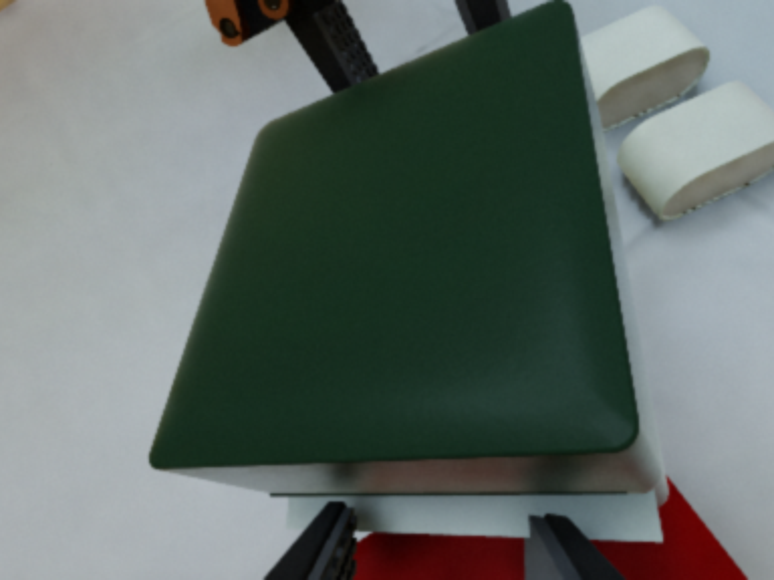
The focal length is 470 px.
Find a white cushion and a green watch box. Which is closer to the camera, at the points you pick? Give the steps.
White cushion: pixel (692, 162), depth ≈ 22.8 cm
Green watch box: pixel (400, 327), depth ≈ 8.6 cm
Comparison: 8.6 < 22.8
Closer: green watch box
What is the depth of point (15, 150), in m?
0.400
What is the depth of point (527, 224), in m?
0.084
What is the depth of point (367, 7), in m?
0.389
